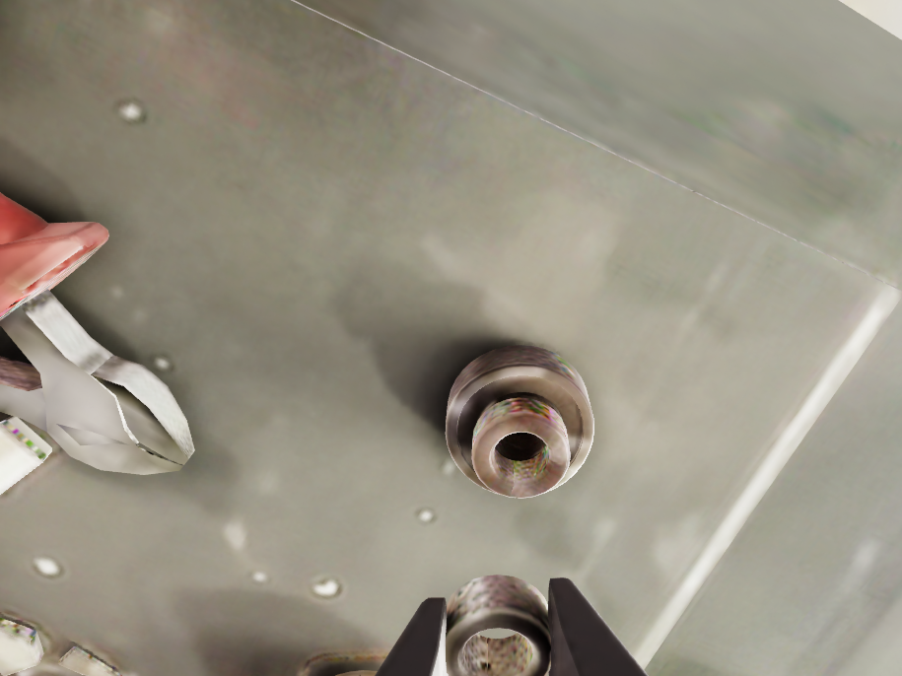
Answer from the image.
> Is the gripper currently to the right of the pale angular fragment located at <78, 664>, so that it must move left?
Yes
> What left-right and up-down translation of the end effector aligns it with the dark metal bushing located at <551, 471>, leaving depth alone? Use mm.
11 right / 1 up
> How much should the hand move up or down, in its own frame, to line up with the pale angular fragment located at <78, 664>? Use mm.
63 down
> Do you know how far the fingertips are from the red handled pliers located at <74, 399>? Use mm. Digits only.
91
> Can you tell how far the dark metal bushing located at <551, 471> is from the camera? Use mm. Digits only.
145
> For this image, determine the depth of the pale angular fragment located at <78, 664>. Use mm. Digits only.
182
